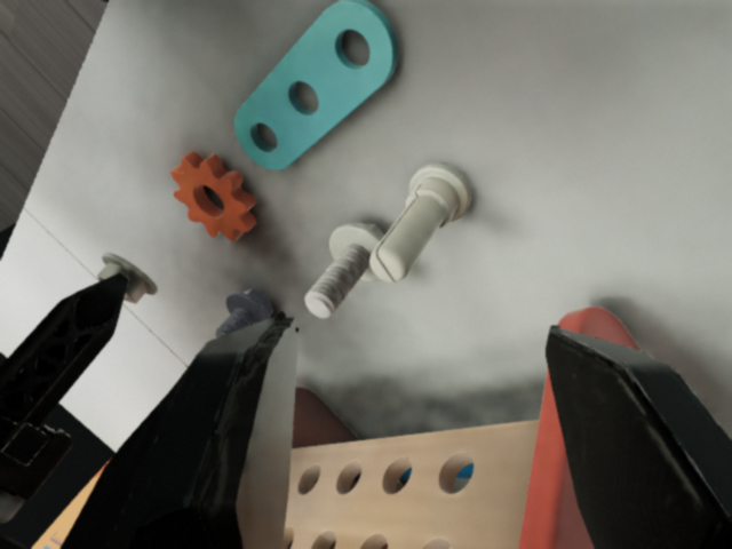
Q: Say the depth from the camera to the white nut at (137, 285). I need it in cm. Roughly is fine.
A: approximately 28 cm
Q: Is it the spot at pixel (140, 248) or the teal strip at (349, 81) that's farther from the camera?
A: the spot at pixel (140, 248)
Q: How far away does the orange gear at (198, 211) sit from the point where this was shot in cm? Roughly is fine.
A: approximately 32 cm
